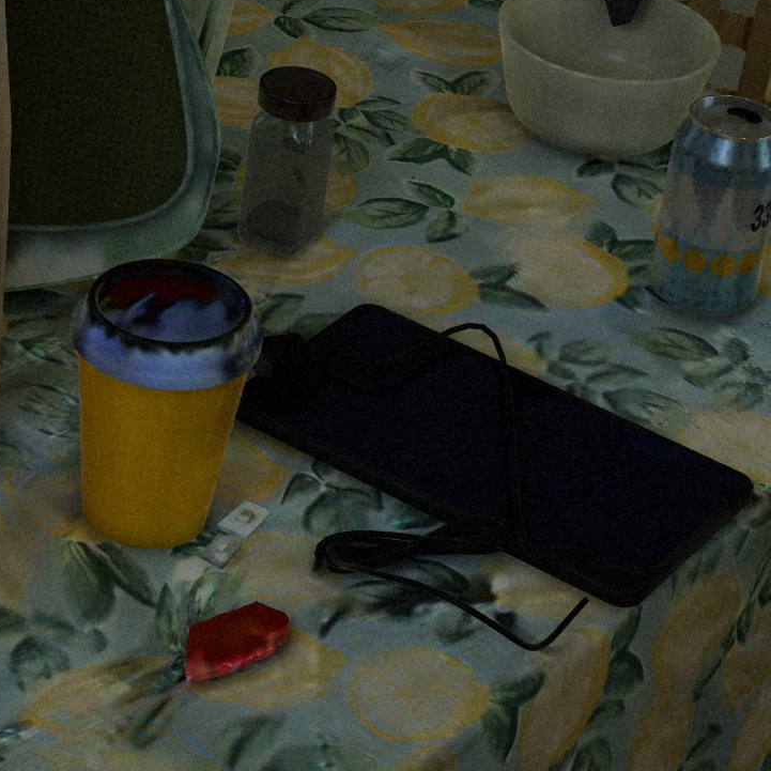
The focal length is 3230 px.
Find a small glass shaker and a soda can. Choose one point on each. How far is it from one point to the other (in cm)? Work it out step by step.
Small glass shaker: pixel (290, 179), depth ≈ 190.4 cm
Soda can: pixel (733, 178), depth ≈ 186.6 cm
Offset in the image plane ≈ 25.5 cm
Depth offset = 190.4 − 186.6 = 3.8 cm
Distance = √(offset in the image plane² + depth offset²) = √(25.5² + 3.8²) = 25.8 cm
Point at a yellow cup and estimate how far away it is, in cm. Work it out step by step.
Position in the image: (149, 410)
Edges: (101, 534), (189, 262)
Size in pixels = √((189 − 101)² + (534 − 262)²) = 286 px
Actual size ≈ 14.7 cm
Depth = focal length × actual size ÷ size in pixels = 3230 × 14.7 ÷ 286 = 166.0 cm
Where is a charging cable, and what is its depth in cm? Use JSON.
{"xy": [388, 552], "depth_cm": 165.7}
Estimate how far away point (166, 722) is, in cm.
154.3
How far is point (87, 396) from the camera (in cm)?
163.3
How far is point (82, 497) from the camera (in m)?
1.676
